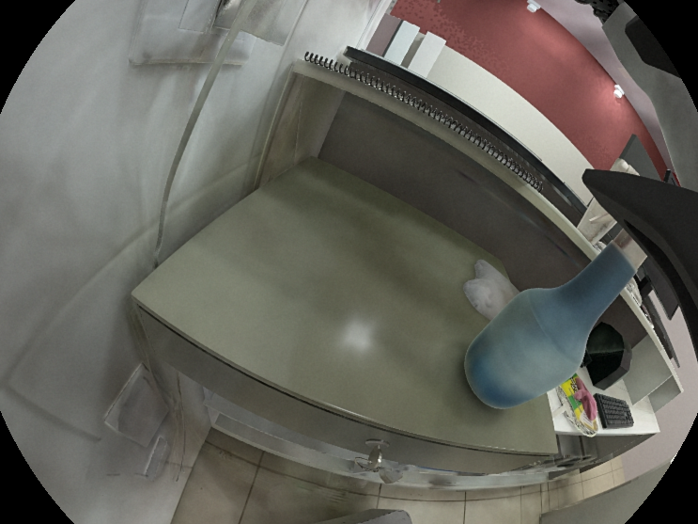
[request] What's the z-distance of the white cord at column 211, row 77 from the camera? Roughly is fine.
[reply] Approximately 8 centimeters.
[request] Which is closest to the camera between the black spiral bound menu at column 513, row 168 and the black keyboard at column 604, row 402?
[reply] The black spiral bound menu is nearer.
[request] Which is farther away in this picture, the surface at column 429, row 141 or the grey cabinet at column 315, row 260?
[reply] It's the surface at column 429, row 141.
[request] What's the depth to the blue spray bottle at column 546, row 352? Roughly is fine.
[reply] The camera is 15 centimeters from the blue spray bottle at column 546, row 352.
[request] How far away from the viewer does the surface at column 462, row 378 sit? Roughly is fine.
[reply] Depth: 23 centimeters.
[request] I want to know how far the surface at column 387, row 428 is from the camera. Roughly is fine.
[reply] The camera is 17 centimeters from the surface at column 387, row 428.
